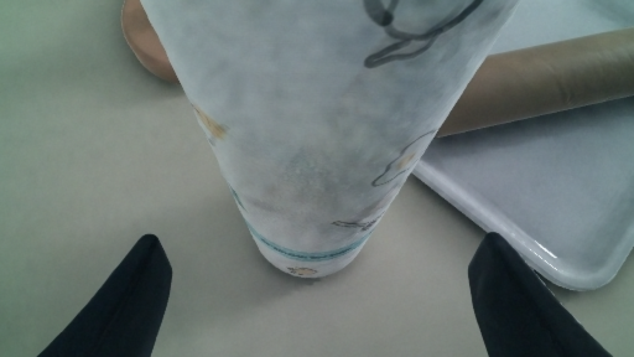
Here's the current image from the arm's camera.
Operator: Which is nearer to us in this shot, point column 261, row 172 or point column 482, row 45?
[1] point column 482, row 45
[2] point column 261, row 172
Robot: 1
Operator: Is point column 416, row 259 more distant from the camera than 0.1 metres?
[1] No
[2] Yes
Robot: 2
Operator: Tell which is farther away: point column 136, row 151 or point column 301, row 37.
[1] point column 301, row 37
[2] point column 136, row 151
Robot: 2
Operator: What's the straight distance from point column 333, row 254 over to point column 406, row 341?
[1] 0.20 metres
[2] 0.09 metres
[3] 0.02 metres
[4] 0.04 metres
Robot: 2
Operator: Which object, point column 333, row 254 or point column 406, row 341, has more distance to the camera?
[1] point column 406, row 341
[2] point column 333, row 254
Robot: 1
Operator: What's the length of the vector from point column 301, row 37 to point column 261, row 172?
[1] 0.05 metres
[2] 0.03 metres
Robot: 1
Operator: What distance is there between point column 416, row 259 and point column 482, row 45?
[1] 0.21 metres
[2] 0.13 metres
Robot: 1
